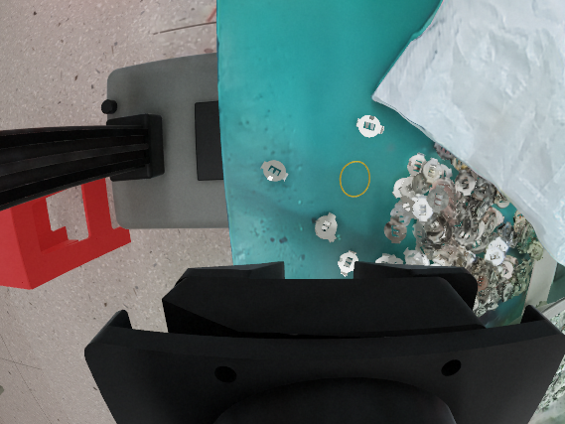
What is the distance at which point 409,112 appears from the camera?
20.5 centimetres

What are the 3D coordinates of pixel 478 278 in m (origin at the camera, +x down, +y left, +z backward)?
(0.056, -0.171, -0.238)

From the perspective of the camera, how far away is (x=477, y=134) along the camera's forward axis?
0.192 m

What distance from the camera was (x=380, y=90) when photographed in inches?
8.71

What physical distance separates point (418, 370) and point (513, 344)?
2.0 centimetres

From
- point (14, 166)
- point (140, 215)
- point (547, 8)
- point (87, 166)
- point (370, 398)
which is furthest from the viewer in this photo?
point (140, 215)

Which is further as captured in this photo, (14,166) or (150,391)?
(14,166)

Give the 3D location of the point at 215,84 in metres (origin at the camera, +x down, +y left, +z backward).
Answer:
(-0.317, 0.168, -0.744)

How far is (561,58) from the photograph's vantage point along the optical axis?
125mm

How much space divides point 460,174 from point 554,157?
87 mm

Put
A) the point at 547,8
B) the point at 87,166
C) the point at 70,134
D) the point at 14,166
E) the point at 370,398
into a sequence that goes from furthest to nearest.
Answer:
the point at 87,166 → the point at 70,134 → the point at 14,166 → the point at 547,8 → the point at 370,398

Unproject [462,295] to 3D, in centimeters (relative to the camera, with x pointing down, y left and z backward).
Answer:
(2.2, -4.7, -7.3)

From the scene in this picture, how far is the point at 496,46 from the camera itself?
15.6 cm

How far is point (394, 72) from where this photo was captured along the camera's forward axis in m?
0.214

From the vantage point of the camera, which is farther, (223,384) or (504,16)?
(504,16)

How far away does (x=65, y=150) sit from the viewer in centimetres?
42.7

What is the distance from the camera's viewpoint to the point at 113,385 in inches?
2.08

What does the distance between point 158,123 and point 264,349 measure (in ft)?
2.629

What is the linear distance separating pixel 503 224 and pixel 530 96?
0.140 m

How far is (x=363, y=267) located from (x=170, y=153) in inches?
30.02

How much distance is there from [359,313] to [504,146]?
19.1cm

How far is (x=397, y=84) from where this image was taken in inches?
8.23

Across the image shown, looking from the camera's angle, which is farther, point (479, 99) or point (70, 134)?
point (70, 134)
